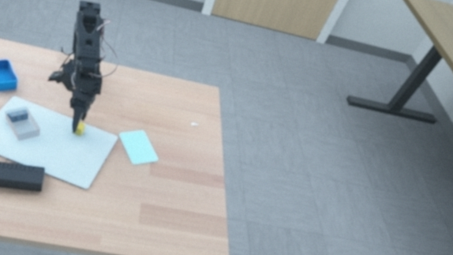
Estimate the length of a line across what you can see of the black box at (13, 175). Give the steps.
True size ≈ 5.8 cm
Opposite edges: (12, 189), (15, 163)
Size in pixels = sqrt((15 - 12)^2 + (189 - 163)^2) = 26 px
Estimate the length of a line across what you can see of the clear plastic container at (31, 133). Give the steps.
True size ≈ 6.2 cm
Opposite edges: (11, 130), (33, 117)
Size in pixels = sqrt((33 - 11)^2 + (130 - 117)^2) = 26 px
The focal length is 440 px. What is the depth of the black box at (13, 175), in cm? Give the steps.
Depth = focal length * true size / size in pixels = 440 * 5.8 / 26 = 98.2 cm
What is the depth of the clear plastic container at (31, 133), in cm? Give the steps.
Depth = focal length * true size / size in pixels = 440 * 6.2 / 26 = 104.9 cm
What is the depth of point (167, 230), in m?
0.986
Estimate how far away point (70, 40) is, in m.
2.680
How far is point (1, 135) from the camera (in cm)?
104.9
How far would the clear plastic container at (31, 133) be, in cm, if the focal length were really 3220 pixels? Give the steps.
Depth = focal length * true size / size in pixels = 3220 * 6.2 / 26 = 767.8 cm
